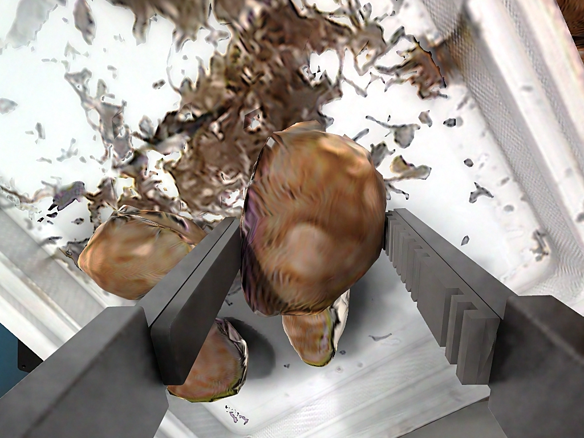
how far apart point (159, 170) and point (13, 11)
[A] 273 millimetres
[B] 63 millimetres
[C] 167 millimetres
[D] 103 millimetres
D
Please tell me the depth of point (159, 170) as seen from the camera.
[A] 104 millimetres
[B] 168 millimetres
B
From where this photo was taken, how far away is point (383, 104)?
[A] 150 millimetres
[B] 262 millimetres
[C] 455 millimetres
A
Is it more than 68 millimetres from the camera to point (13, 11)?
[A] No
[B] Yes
B
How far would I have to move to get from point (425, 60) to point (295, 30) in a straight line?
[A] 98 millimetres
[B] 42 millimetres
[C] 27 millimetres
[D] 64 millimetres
D
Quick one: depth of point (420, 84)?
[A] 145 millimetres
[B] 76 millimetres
A
